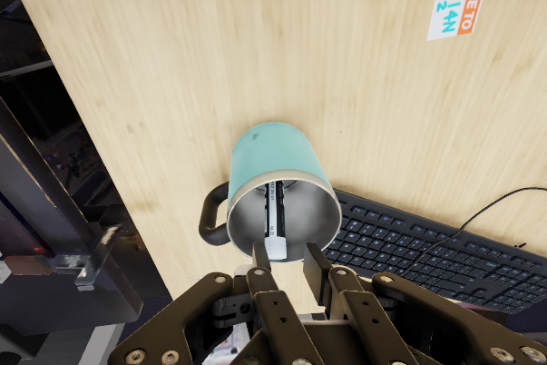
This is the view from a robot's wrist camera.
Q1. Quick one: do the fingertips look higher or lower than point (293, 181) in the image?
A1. The fingertips are lower in the image.

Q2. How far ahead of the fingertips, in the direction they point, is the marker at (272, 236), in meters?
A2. That'd be 0.046 m.

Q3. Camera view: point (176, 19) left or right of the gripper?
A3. Left, judging by the image.

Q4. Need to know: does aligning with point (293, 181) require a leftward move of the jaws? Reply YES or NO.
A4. NO

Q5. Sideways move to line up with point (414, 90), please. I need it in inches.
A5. Approximately 5.6 in right.

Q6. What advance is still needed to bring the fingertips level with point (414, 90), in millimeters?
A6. Point (414, 90) is 107 mm ahead.

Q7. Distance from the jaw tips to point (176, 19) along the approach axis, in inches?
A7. 3.5 in from the fingertips.

